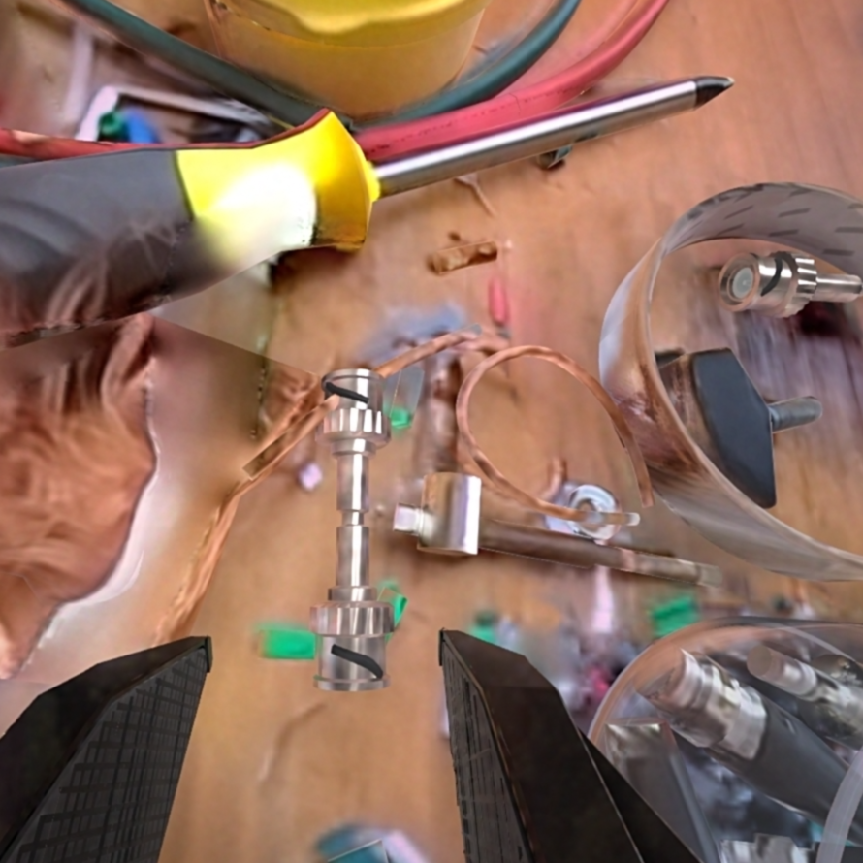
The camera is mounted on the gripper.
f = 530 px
closer to the fingers: the clear adhesive tape roll at pixel column 794, row 207 or the silver bnc double connector at pixel column 352, row 442 -> closer: the silver bnc double connector
Is the gripper lined up with the silver bnc connector at pixel column 766, row 280 to within 4 centimetres? -> no
What is the forward (approach-axis) distance from the jaw tips to the silver bnc connector at pixel column 766, row 280, in centimeters? -> 4.4 centimetres along the approach axis.
Across and up/down, how far is the yellow flux jar at pixel column 429, row 49 from where the TCP is pointing, in centimeters? -> 1.8 centimetres to the right and 10.2 centimetres up to line up with the yellow flux jar at pixel column 429, row 49.
What is the Euclidean distance from the gripper fingertips to pixel column 268, row 230, in centimeters? -> Roughly 7.4 centimetres.
How far past the fingertips, in the pointing direction, is the yellow flux jar at pixel column 429, row 49, in centimeters? -> Roughly 5.3 centimetres ahead of the tips.
